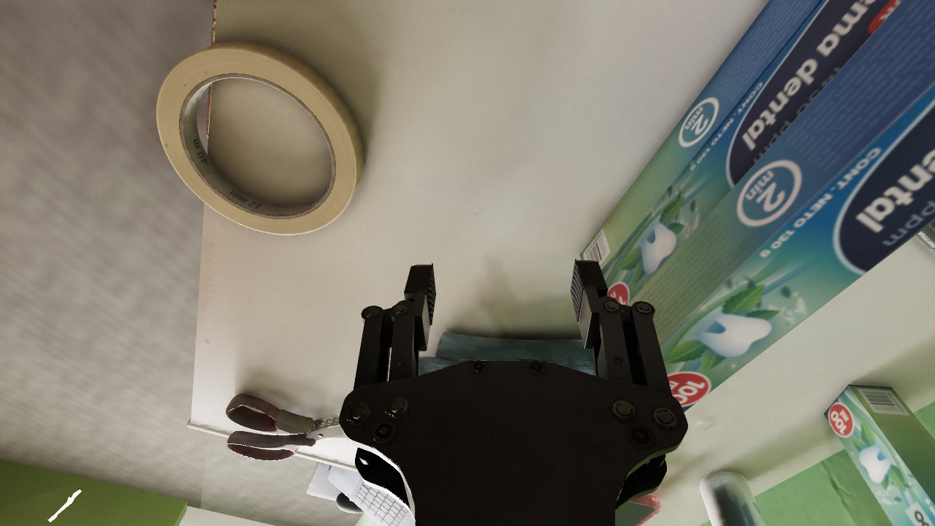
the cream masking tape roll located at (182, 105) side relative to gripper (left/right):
Left.
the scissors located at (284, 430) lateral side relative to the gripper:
Left.
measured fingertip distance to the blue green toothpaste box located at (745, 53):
14.6 cm.
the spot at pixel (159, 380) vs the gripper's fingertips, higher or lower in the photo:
Lower.
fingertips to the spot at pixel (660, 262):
7.8 cm.
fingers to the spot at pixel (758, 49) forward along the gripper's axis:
7.0 cm.
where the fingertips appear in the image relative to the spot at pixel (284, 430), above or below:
Above.
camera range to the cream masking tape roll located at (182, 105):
22.3 cm.
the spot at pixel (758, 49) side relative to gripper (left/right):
Right.
